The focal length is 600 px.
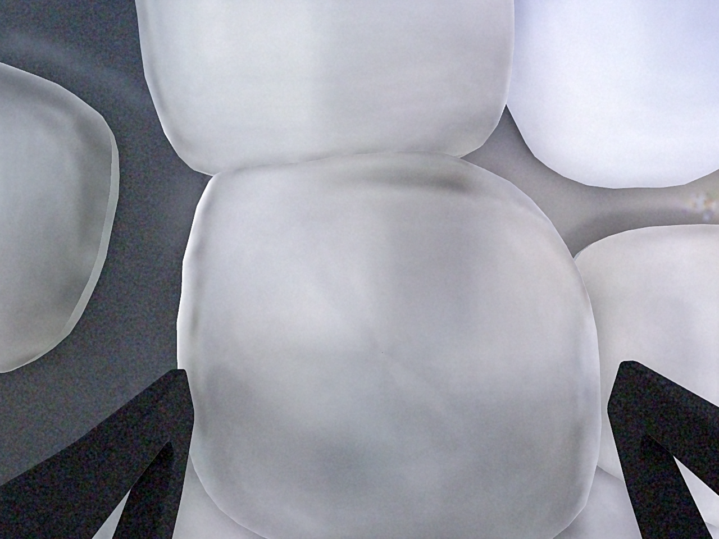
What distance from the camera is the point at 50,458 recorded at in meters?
0.09

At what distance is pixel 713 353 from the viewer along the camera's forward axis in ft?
0.49

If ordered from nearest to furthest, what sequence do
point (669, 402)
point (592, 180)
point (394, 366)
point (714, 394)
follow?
point (669, 402) → point (394, 366) → point (714, 394) → point (592, 180)

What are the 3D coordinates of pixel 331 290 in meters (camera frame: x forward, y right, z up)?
(0.128, -0.006, -0.004)

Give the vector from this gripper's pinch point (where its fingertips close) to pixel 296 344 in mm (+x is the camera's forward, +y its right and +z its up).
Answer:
(1, -22, 9)

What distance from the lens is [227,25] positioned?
5.03 inches

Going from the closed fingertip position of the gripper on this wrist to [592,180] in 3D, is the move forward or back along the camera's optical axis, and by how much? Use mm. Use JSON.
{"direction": "forward", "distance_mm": 52}

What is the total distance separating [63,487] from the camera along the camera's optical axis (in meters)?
0.08

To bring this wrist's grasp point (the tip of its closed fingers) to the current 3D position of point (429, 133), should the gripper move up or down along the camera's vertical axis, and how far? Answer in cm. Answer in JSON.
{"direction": "up", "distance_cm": 5.6}

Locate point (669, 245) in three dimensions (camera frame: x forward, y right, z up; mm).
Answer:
(159, 82, 6)

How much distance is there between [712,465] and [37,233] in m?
0.16

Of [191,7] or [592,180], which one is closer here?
[191,7]

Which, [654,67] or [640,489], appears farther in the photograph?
[654,67]

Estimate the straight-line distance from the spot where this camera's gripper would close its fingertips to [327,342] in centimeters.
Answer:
1.8

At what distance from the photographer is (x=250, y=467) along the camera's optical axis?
12.8 cm

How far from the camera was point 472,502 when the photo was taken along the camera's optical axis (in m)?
0.12

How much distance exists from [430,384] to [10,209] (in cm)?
12.0

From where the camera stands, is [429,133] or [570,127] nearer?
[429,133]

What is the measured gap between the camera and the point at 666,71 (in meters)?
0.16

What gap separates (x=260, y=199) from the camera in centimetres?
13.5

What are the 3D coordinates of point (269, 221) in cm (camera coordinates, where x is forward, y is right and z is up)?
(13.3, -2.0, 1.1)

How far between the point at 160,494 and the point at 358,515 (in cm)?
4.0

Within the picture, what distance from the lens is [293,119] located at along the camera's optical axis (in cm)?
13.1

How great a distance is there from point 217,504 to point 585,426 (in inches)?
3.25

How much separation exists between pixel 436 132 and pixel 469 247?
29 millimetres

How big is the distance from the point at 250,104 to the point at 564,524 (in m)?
0.11

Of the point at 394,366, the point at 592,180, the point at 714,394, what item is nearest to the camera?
the point at 394,366
